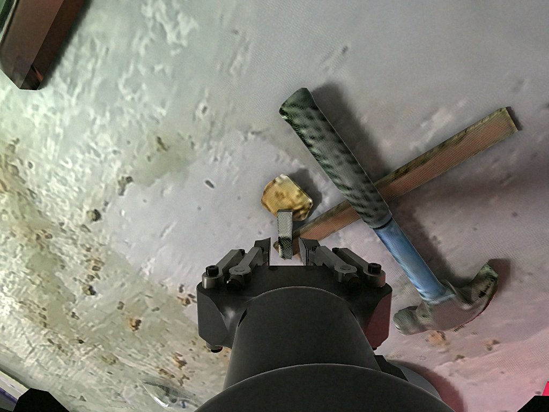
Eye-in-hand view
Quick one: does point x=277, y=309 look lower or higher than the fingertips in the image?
Lower.
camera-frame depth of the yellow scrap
~250 mm.
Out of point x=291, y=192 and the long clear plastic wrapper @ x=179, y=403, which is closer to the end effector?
Point x=291, y=192.
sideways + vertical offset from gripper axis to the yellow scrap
Left: 1 mm; up: 45 mm.
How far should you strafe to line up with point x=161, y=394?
Left: 203 mm.
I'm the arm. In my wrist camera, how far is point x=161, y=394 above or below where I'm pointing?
Down: 316 mm.
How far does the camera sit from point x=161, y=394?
~428 mm.
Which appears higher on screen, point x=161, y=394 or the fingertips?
The fingertips.
